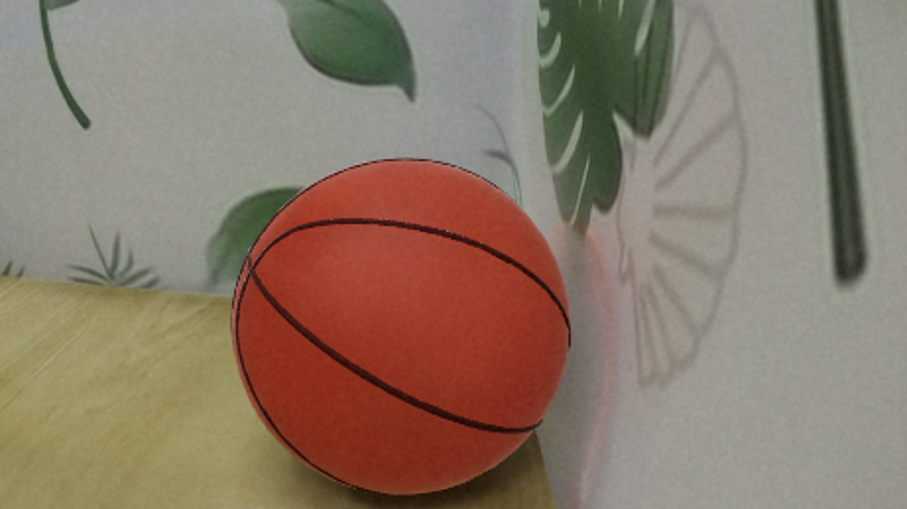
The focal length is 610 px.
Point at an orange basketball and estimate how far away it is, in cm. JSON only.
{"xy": [408, 268], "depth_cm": 17.7}
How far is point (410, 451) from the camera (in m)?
0.18
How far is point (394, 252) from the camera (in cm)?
17.9
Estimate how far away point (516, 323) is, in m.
0.18
